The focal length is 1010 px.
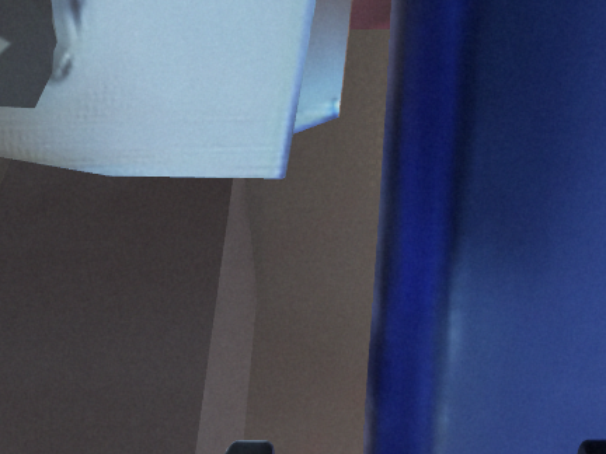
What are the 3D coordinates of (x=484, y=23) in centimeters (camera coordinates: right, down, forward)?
(1.6, -1.8, 8.7)

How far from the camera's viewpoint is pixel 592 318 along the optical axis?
0.11m

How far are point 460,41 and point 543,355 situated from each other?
40 millimetres

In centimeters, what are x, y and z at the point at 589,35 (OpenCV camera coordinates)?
(2.5, -1.6, 8.7)

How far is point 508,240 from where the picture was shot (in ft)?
0.33

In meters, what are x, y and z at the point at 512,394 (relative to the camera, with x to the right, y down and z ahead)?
(0.024, 0.020, 0.116)

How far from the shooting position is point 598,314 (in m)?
0.11

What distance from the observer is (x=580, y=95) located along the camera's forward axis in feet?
0.30

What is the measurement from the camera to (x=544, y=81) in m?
0.09

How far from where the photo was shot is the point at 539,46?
0.09m

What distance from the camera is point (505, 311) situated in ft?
0.35

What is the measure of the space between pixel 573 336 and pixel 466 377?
0.01 metres

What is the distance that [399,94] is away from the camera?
9.6 centimetres

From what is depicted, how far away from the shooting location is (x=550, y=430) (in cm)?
12.0
